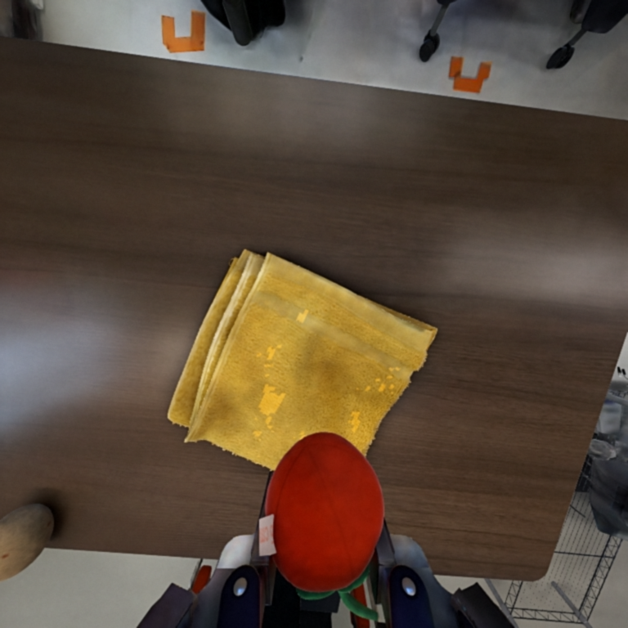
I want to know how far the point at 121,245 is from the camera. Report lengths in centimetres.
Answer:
16.5
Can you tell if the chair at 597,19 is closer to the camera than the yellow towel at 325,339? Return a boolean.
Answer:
false
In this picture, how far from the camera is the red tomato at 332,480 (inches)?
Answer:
3.2
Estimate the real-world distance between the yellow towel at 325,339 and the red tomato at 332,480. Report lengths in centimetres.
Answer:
9.1
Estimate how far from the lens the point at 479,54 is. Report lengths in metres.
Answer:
0.762
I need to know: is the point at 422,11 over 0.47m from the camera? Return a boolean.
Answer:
true
